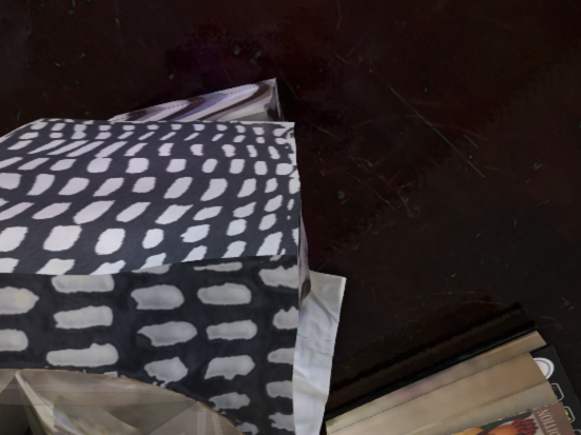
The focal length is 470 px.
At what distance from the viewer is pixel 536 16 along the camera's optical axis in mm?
309

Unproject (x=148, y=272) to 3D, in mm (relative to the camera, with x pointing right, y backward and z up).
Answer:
(-26, -85, -10)

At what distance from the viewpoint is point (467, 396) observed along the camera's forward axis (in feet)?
1.275

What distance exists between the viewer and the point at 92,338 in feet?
0.289

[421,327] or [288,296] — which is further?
[421,327]

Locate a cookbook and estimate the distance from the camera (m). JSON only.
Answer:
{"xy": [469, 428], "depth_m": 0.387}

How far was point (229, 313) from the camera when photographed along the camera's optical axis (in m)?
0.088

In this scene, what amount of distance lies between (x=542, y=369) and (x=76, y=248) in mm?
418

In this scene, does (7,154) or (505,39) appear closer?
(7,154)

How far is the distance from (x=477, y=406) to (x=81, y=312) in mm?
375

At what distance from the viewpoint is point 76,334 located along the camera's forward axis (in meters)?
0.088

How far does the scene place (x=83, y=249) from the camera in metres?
0.093

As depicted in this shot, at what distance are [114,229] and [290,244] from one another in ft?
0.134

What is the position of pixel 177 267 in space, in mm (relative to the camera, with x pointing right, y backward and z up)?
(-21, -84, -9)

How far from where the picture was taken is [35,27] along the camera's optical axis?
302 mm

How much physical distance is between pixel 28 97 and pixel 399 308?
1.079 feet

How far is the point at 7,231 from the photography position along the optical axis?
97 millimetres

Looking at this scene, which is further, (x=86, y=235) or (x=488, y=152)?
(x=488, y=152)
